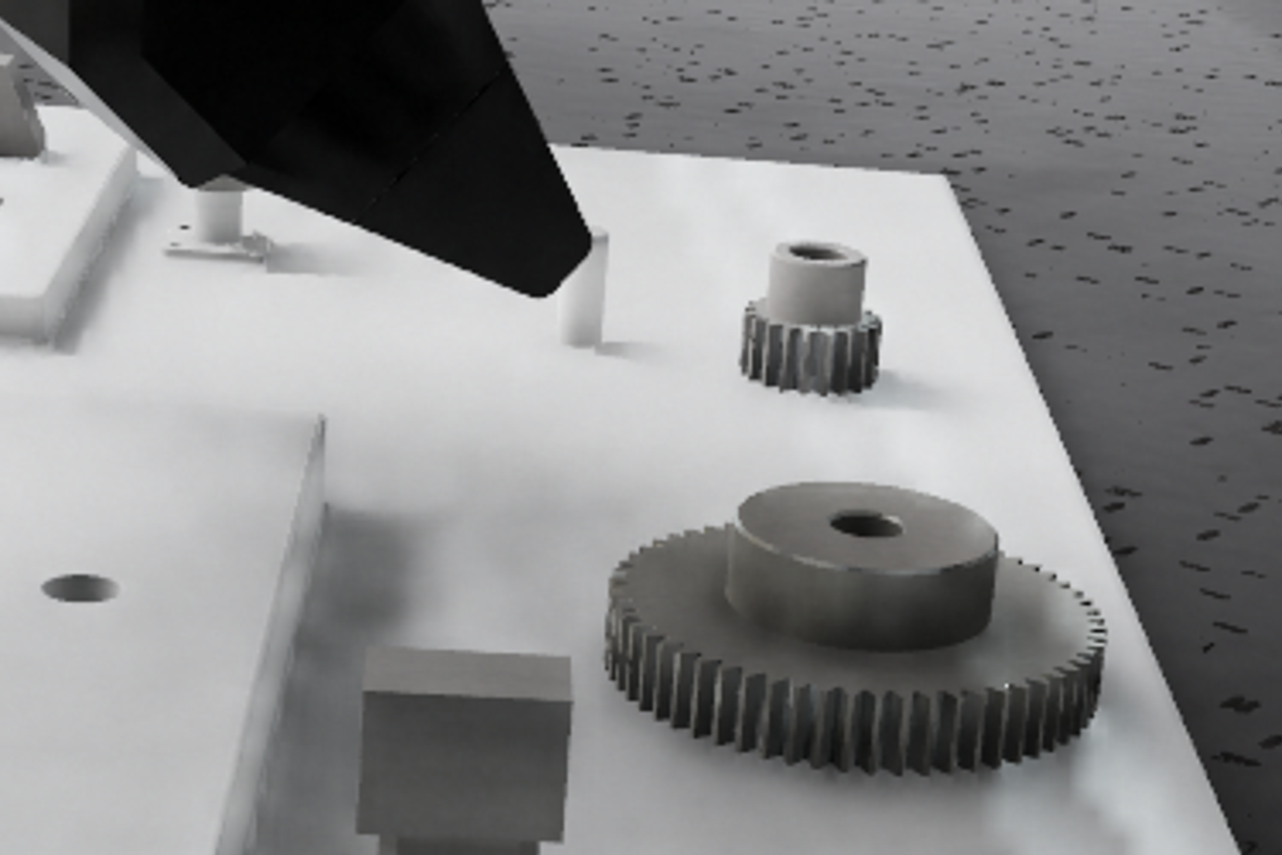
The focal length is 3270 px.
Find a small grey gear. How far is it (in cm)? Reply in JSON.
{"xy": [801, 312], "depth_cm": 52.5}
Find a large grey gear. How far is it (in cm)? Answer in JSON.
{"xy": [801, 569], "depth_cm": 39.4}
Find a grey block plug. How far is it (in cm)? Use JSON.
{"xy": [432, 743], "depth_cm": 33.0}
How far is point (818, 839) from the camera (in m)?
0.367
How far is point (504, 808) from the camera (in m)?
0.333
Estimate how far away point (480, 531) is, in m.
0.451
